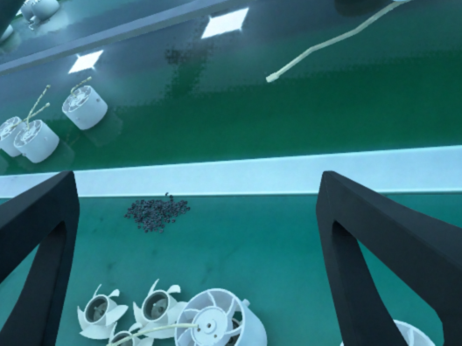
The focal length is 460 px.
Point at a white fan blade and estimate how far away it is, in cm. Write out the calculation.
Location: (95, 310)
Edge pixels: (84, 336), (114, 290)
Apparent size = √((114 − 84)² + (336 − 290)²) = 55 px
Physical size ≈ 4.5 cm
Depth = focal length × physical size ÷ apparent size = 460 × 4.5 ÷ 55 = 37.6 cm
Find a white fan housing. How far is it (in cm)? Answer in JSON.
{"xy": [202, 317], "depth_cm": 29.3}
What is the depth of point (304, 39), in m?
0.491
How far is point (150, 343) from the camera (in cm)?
33.2
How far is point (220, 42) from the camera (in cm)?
58.0
